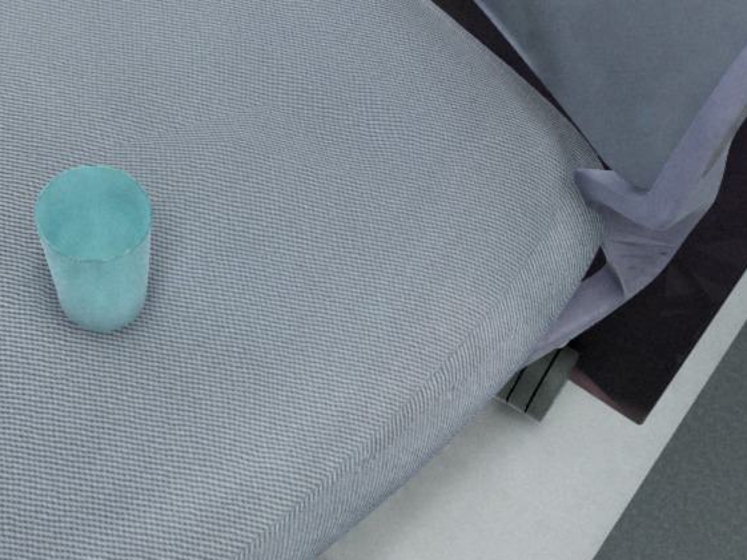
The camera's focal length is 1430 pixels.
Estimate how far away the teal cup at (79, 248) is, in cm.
58.3
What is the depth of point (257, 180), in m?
0.685
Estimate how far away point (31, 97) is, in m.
0.694
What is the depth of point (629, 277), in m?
0.764
